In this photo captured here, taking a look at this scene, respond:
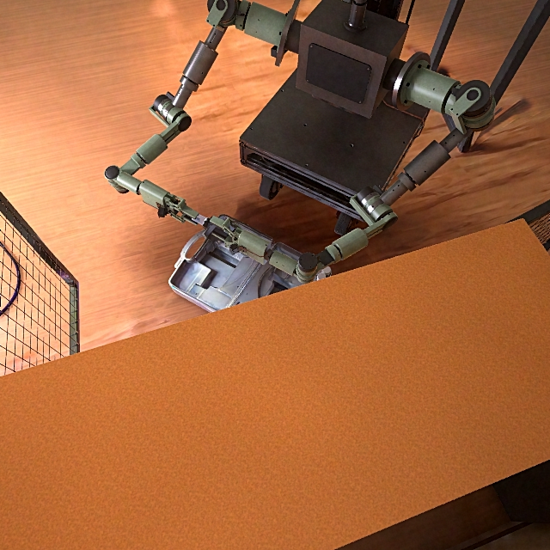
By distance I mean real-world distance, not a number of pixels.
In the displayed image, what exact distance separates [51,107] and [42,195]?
0.520 m

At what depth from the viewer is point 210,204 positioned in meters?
1.920

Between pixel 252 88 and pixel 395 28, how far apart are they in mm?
1079

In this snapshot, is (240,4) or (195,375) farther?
(240,4)

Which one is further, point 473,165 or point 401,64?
point 473,165

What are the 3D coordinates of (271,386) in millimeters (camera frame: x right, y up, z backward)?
(-7, -192, -778)

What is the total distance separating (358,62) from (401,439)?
1.043 metres

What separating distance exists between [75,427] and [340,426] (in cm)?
43.6

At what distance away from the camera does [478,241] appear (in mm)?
926

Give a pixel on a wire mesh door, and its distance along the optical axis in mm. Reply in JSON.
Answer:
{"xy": [10, 209], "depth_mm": 1149}

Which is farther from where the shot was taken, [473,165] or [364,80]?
[473,165]

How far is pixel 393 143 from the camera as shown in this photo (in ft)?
5.268

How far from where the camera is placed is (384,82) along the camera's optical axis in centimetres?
135.5

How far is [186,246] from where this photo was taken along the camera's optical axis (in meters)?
1.732

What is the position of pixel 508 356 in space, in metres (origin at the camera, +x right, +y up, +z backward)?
(0.422, -0.147, -0.816)

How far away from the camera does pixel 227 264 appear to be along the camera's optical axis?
1.756m

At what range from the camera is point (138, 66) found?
230.0cm

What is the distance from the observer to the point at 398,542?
1.372 meters
